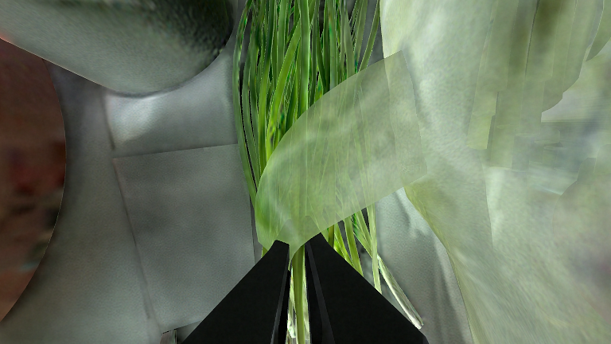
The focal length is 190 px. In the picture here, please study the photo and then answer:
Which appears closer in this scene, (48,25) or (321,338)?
(321,338)

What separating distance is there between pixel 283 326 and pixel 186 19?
0.200 m

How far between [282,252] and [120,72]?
18.9 cm

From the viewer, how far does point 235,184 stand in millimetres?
178

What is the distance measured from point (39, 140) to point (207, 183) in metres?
0.133

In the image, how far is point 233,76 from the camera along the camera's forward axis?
0.580 ft

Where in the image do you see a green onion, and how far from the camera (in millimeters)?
(303, 80), 107 millimeters

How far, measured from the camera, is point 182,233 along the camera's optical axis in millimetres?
173

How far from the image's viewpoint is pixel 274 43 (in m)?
0.156

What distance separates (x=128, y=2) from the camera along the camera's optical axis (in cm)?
10.8

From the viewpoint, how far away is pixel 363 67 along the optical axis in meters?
0.166

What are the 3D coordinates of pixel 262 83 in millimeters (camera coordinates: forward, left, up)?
(121, 27, 57)

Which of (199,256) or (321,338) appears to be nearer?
(321,338)

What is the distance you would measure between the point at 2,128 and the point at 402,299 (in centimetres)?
34.5

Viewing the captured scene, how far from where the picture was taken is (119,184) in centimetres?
17.2

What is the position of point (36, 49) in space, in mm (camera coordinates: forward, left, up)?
(122, 173, 79)

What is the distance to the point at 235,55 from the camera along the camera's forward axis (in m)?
0.175
